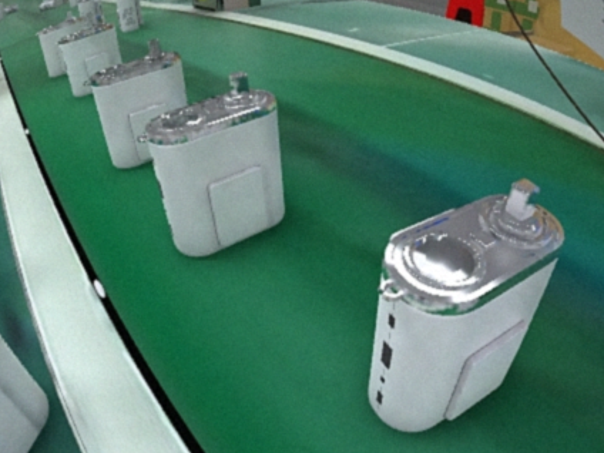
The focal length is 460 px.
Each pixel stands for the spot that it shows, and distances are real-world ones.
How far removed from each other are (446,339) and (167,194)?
167 mm

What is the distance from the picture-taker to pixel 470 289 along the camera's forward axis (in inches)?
4.92

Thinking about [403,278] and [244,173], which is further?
[244,173]

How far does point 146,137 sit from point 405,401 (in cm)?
17.2

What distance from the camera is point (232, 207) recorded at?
251 millimetres

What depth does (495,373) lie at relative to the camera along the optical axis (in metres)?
0.162

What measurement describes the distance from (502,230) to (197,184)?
0.153 metres

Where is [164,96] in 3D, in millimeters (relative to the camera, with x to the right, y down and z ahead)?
(-107, -103, 340)

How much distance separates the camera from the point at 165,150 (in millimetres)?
220

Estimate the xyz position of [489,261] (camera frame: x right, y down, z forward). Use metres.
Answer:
(0.058, 0.010, 0.134)

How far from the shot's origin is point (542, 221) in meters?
0.143

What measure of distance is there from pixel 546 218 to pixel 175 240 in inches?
7.75

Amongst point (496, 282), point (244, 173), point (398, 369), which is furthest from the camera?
point (244, 173)

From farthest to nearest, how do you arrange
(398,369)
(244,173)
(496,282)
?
(244,173), (398,369), (496,282)

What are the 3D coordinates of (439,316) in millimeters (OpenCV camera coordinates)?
(39, 25, 124)

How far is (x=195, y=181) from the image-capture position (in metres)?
0.233

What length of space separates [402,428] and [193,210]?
0.501 ft

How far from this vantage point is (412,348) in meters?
0.137

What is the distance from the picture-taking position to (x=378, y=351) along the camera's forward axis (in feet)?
0.511

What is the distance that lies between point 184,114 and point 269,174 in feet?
0.194

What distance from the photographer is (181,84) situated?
1.138 feet

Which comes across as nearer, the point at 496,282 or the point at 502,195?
the point at 496,282
